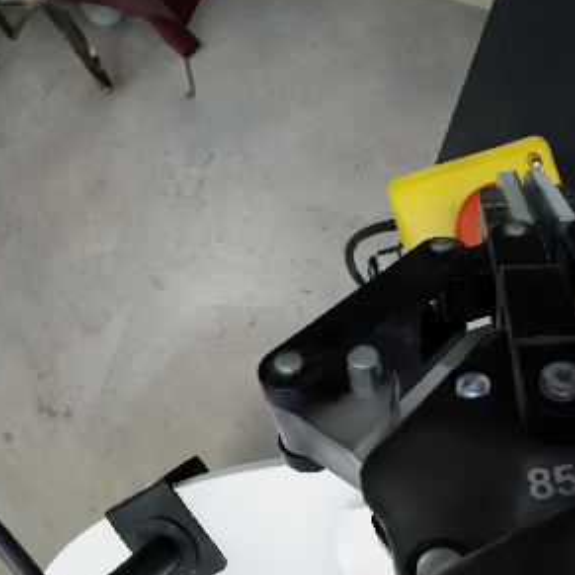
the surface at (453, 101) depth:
100.7 centimeters.
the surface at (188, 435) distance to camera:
115.6 centimeters.
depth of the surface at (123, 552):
40.6 centimeters.
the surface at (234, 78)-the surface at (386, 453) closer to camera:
The surface at (386, 453).
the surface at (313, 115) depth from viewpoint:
108.3 centimeters.
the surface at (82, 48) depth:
102.6 centimeters.
